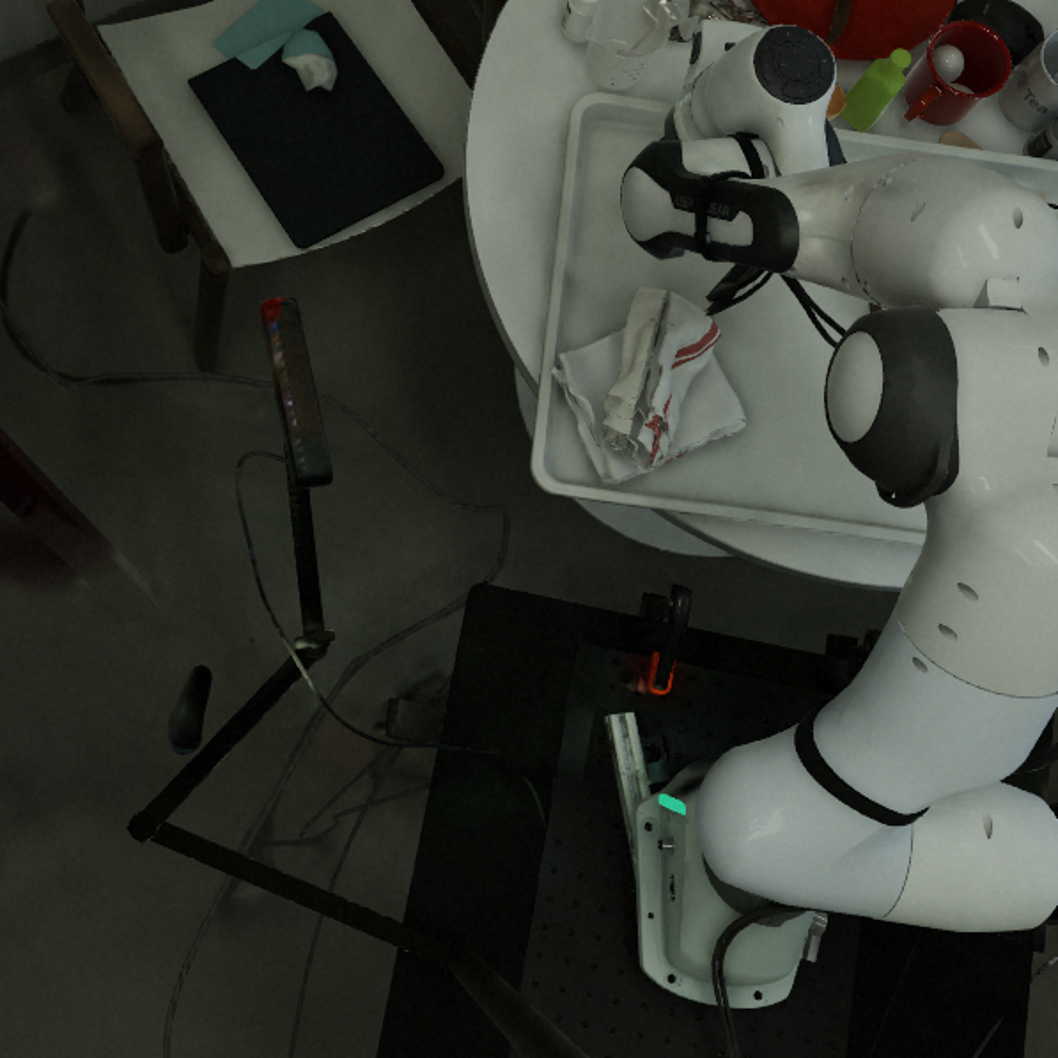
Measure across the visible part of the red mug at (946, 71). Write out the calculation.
Actual size ≈ 8.4 cm
Endpoints: (926, 51), (979, 104)
Size in pixels = √((979 - 926)² + (104 - 51)²) = 75 px
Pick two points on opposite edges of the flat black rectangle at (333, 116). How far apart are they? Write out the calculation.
Actual size ≈ 22.6 cm
Endpoints: (247, 173), (382, 84)
Size in pixels = √((382 - 247)² + (173 - 84)²) = 162 px
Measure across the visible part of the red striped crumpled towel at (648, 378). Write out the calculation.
Actual size ≈ 16.4 cm
Endpoints: (616, 449), (684, 299)
Size in pixels = √((684 - 616)² + (449 - 299)²) = 165 px
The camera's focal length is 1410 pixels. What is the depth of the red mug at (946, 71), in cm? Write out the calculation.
Depth = focal length × actual size / size in pixels = 1410 × 8.4 / 75 = 157.9 cm
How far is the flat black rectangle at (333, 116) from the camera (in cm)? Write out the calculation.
Depth = focal length × actual size / size in pixels = 1410 × 22.6 / 162 = 196.7 cm
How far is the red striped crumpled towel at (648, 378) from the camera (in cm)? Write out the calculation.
Depth = focal length × actual size / size in pixels = 1410 × 16.4 / 165 = 140.1 cm
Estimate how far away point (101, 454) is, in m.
2.19
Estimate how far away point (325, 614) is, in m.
2.14
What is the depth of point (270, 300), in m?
1.25
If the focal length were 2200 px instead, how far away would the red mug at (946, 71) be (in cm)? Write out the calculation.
Depth = focal length × actual size / size in pixels = 2200 × 8.4 / 75 = 246.4 cm
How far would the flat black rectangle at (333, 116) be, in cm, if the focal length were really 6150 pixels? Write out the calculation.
Depth = focal length × actual size / size in pixels = 6150 × 22.6 / 162 = 858.0 cm
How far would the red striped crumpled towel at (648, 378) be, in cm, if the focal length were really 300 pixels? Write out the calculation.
Depth = focal length × actual size / size in pixels = 300 × 16.4 / 165 = 29.8 cm
